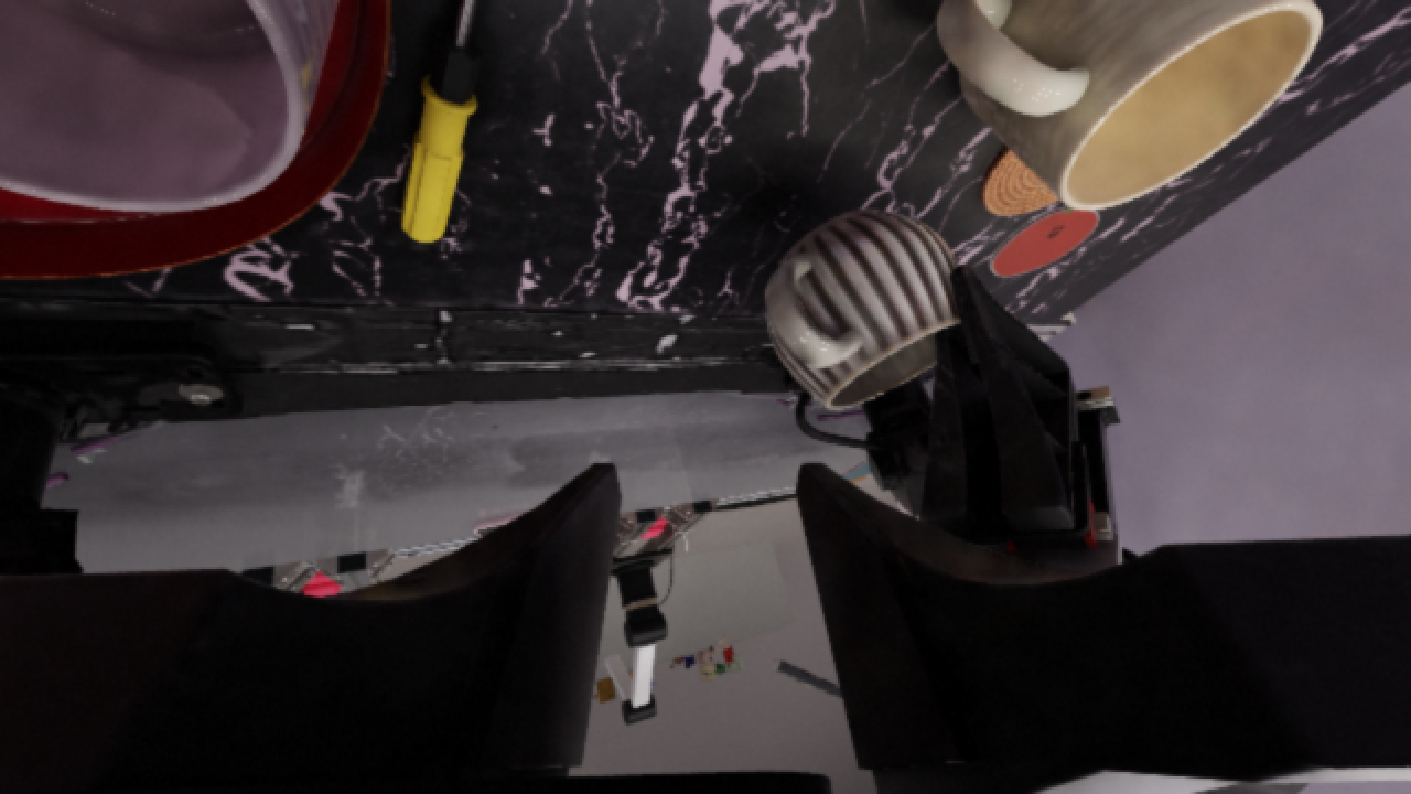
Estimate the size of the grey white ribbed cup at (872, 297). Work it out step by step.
True span ~ 9.6 cm
Opposite edges: (778, 354), (950, 251)
Span in the image = sqrt((950 - 778)**2 + (354 - 251)**2) = 200 px
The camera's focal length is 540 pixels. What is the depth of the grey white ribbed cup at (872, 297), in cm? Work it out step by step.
Depth = focal length * true span / span in the image = 540 * 9.6 / 200 = 25.9 cm
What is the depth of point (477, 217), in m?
0.283
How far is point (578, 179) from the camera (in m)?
0.279
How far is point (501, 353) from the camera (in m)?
0.401
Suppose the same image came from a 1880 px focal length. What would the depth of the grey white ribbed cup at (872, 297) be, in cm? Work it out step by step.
Depth = focal length * true span / span in the image = 1880 * 9.6 / 200 = 90.2 cm
